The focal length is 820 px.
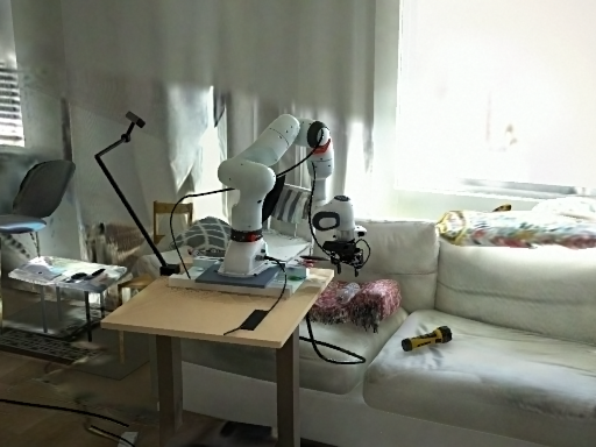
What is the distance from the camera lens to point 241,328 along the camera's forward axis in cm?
258.3

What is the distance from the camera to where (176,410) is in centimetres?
305.4

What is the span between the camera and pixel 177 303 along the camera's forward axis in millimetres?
2806

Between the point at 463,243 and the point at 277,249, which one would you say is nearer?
the point at 463,243

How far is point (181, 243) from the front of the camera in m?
3.806

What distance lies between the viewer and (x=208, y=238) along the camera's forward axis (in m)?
3.825

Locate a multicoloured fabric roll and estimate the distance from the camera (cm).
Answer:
[530, 231], 332.4 cm

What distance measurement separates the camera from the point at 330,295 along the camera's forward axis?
3.589 meters

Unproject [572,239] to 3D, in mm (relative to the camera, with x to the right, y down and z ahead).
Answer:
(1080, 62, 3224)

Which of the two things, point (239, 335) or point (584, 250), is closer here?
point (239, 335)

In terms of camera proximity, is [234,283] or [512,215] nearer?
[234,283]

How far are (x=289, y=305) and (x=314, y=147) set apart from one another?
64.9 centimetres

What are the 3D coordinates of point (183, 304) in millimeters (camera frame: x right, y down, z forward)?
(-392, 276, 2795)

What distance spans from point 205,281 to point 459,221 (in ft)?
3.935

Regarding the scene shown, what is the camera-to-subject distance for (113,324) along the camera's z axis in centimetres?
263.8

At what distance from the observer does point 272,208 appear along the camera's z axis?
3.713 metres

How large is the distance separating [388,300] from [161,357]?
100.2cm

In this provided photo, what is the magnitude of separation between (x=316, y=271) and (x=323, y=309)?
391mm
